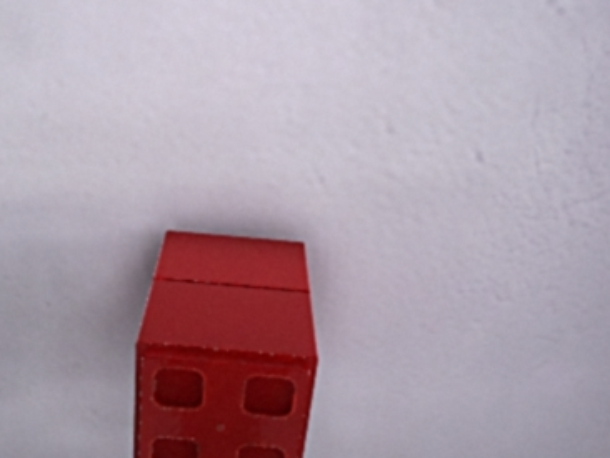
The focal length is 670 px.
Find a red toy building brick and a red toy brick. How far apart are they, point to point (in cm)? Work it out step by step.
Red toy building brick: at (235, 423), depth ≈ 11.7 cm
Red toy brick: at (214, 253), depth ≈ 14.1 cm
Offset across the image ≈ 2.7 cm
Depth offset = 14.1 - 11.7 = 2.4 cm
Straight-line distance = sqrt(offset across the image^2 + depth offset^2) = sqrt(2.7^2 + 2.4^2) = 3.6 cm
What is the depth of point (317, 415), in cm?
16.9
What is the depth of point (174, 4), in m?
0.130
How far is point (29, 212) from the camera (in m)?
0.150
